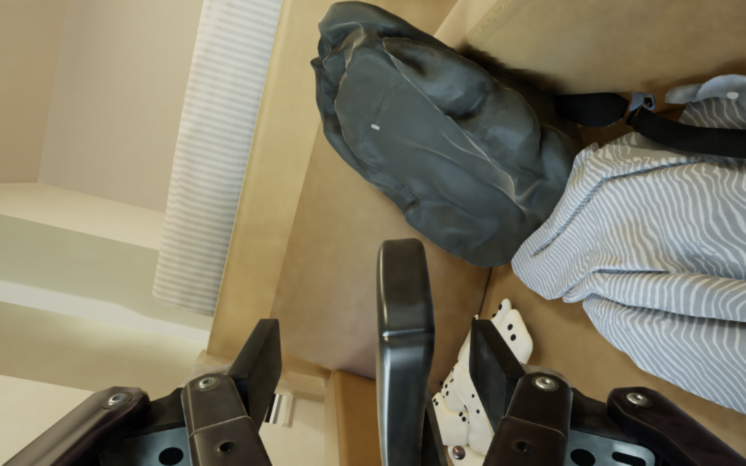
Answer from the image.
[INFO] the surface at <580, 283> separation from fingertips: 36.5 cm.
[INFO] the surface at <707, 196> separation from fingertips: 33.3 cm.
[INFO] the surface at <657, 209> separation from fingertips: 34.3 cm.
